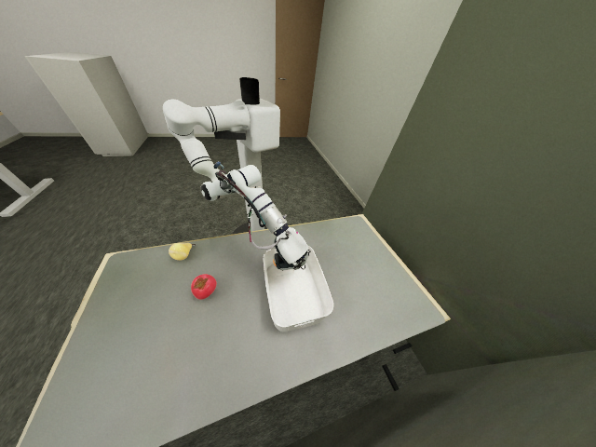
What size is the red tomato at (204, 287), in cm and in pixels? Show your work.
Real size ≈ 7.7 cm
Edge pixels: (195, 278), (211, 294)
Apparent size = √((211 - 195)² + (294 - 278)²) = 23 px
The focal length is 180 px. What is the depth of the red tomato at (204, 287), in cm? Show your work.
Distance from the camera = focal length × real size / apparent size = 180 × 7.7 / 23 = 60.3 cm
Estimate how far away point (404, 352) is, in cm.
124.4
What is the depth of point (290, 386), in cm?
48.4
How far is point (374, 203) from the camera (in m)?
1.405
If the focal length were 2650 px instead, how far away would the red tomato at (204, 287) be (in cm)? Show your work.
Distance from the camera = focal length × real size / apparent size = 2650 × 7.7 / 23 = 887.2 cm
